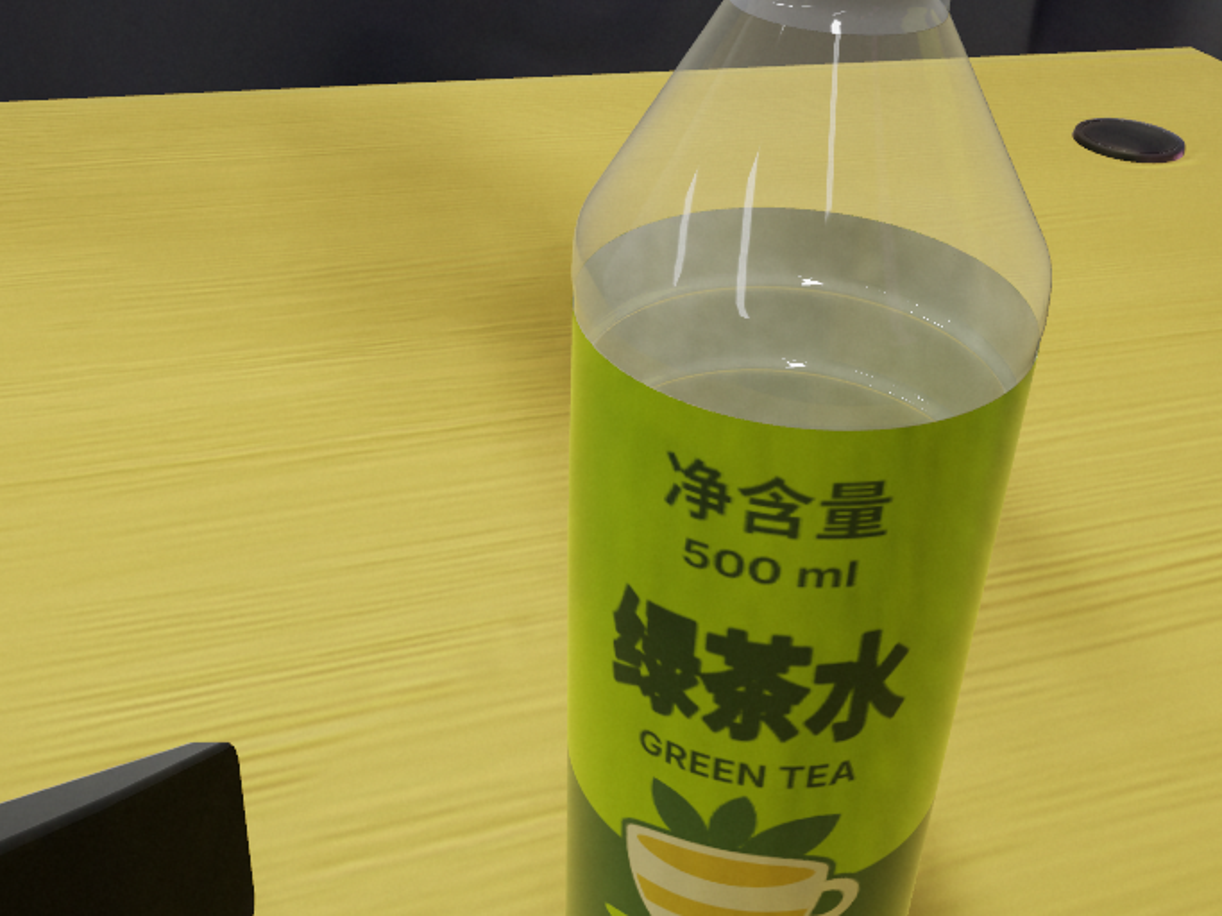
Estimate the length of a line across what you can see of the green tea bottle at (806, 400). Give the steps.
True size ≈ 5.9 cm
Edge pixels: (571, 397), (1026, 404)
Size in pixels = √((1026 − 571)² + (404 − 397)²) = 455 px
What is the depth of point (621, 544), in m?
0.169
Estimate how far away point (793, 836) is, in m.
0.186
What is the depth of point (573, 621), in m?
0.192
